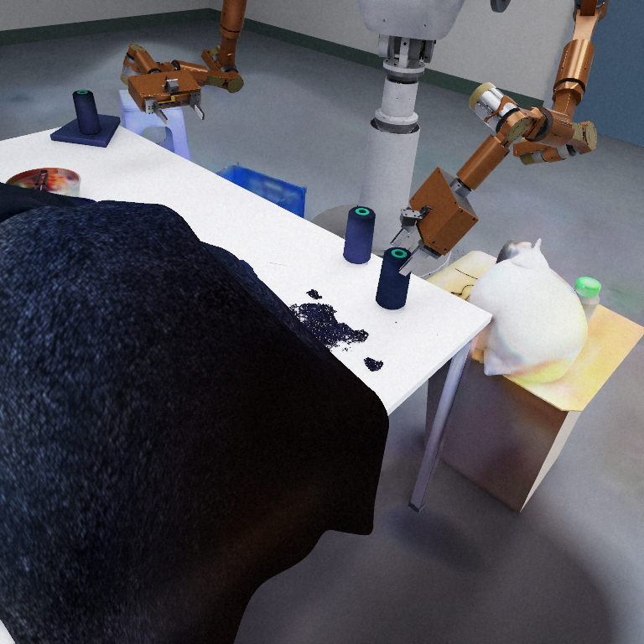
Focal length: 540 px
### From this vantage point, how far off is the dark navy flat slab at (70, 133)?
1.584 m.

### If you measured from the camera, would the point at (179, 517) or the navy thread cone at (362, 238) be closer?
The point at (179, 517).

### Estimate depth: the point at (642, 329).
1.269 m.

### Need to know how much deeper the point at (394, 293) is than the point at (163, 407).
0.445 m.

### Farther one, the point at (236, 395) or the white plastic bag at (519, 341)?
The white plastic bag at (519, 341).

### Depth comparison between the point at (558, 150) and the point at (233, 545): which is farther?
The point at (558, 150).

